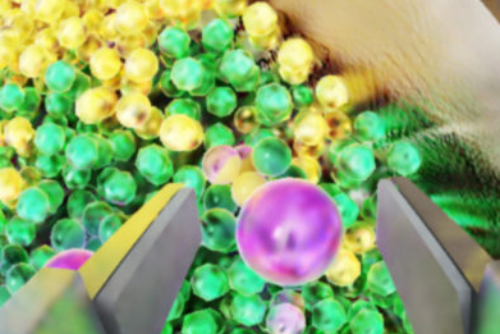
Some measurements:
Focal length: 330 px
To line up with point <406, 96>, the gripper must shift right.
The gripper's remaining advance to be level with point <406, 96> is four centimetres.
